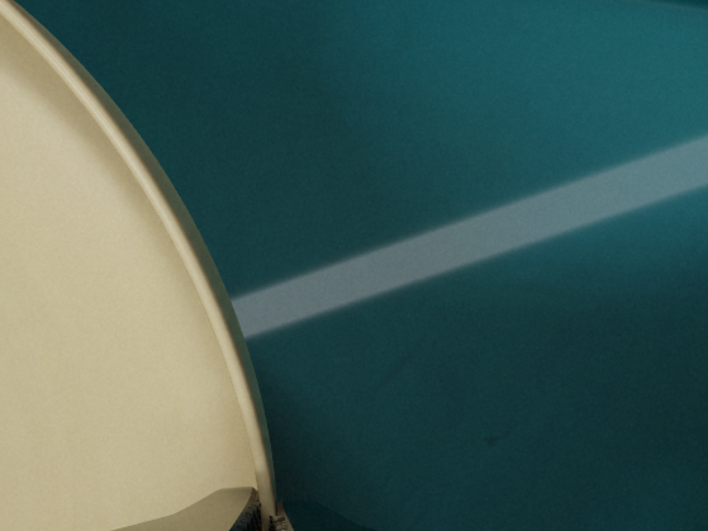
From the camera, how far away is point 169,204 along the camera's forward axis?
0.146 metres

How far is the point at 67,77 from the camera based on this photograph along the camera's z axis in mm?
145

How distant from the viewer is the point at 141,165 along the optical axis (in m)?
0.145

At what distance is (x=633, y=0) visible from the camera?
231 mm

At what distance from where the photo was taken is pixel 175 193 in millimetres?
159

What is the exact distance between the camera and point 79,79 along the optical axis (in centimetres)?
14.5

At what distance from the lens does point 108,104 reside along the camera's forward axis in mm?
152
